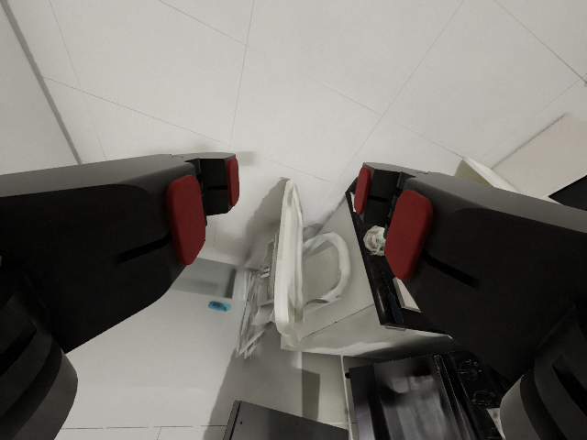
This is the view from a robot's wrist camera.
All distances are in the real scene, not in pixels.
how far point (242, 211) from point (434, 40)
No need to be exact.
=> 40 inches
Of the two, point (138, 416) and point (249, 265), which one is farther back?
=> Point (249, 265)
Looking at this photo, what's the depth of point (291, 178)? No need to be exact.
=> 37 inches
